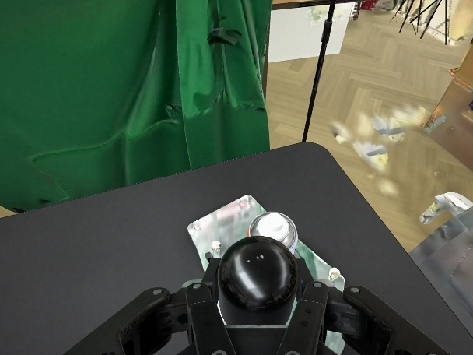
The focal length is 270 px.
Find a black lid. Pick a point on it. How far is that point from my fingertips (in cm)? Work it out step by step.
Where the fingertips would meet: pixel (258, 271), depth ≈ 19.2 cm
Black lid: pixel (261, 261), depth ≈ 15.8 cm
Ahead = object depth - fingertip depth = 15.8 - 19.2 = -3.4 cm
Right of the fingertips ≈ 0.2 cm
Down from the fingertips ≈ -1.6 cm
Distance = √(ahead² + right² + down²) = √((-3.4)² + 0.2² + (-1.6)²) = 3.8 cm
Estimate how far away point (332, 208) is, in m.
0.497
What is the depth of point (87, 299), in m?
0.382
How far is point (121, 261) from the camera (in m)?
0.418
